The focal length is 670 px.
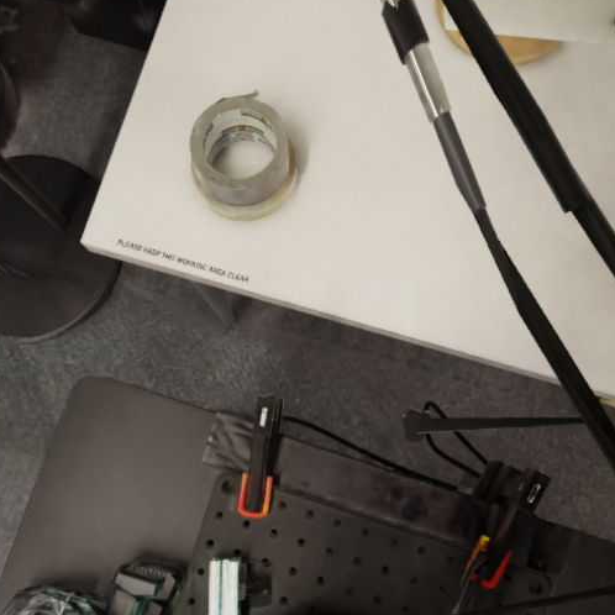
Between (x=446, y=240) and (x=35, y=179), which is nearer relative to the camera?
(x=446, y=240)

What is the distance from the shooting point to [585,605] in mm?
587

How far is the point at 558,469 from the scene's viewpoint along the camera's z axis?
4.658ft

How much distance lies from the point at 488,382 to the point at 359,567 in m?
0.94

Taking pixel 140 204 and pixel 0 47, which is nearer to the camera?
pixel 140 204

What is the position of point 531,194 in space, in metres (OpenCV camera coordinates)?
(0.248, -0.125, 0.757)

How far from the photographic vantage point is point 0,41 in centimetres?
158.8

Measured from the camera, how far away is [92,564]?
59.1cm

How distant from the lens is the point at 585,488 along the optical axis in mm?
1413

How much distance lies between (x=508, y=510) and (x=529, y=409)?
36.13 inches

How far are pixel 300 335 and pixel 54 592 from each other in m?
0.96

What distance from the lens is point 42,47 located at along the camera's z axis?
158.7 cm

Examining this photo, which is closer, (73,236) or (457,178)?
(457,178)

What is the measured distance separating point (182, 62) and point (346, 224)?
0.27m

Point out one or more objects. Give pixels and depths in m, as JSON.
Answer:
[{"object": "grey tape roll", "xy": [261, 188], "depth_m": 0.685}, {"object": "beige tape roll", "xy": [288, 185], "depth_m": 0.727}]

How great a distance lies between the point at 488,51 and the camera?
0.08 m

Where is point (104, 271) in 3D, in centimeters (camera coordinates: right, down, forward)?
(-44.4, -7.9, 145.1)

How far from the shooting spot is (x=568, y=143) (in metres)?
0.77
